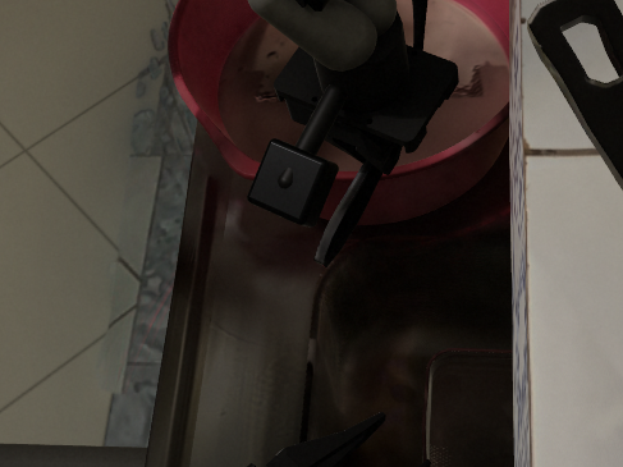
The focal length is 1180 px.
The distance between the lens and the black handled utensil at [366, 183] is 31.9 inches.
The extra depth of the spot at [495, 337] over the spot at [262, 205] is 16.4 inches.
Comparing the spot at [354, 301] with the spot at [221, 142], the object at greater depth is the spot at [354, 301].
